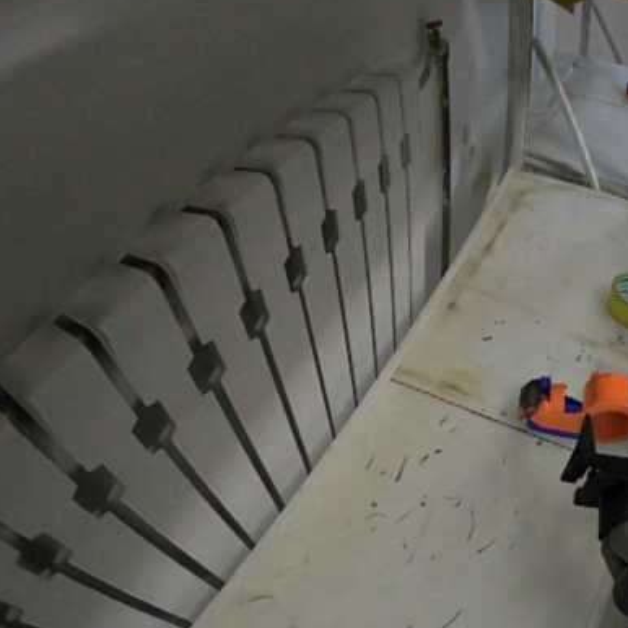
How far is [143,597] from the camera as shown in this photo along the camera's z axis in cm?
40.2

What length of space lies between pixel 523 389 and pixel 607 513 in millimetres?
233

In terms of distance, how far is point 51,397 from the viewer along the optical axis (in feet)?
0.87

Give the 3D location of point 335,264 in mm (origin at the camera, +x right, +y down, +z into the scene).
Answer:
(27, -60, 572)

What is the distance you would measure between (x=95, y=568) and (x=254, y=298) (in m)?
0.29

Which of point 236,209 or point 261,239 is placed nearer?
point 236,209

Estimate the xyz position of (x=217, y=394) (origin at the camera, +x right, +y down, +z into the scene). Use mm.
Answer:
(-92, 77, 441)

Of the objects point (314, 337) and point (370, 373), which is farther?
point (370, 373)

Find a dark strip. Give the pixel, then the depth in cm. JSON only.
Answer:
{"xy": [433, 57], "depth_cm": 74.8}

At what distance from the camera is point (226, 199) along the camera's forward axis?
37.5 centimetres

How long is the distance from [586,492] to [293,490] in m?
0.39

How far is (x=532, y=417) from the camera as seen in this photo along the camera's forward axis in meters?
0.55

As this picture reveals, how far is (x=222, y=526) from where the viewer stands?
1.625 feet

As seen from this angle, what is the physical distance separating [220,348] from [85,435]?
0.14 meters

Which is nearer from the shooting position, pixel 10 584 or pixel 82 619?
pixel 10 584

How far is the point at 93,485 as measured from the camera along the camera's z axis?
33.0 cm

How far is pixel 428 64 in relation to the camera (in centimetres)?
72.2

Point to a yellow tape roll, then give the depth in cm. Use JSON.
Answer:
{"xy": [623, 287], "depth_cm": 70.2}

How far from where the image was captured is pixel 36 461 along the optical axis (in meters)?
0.27
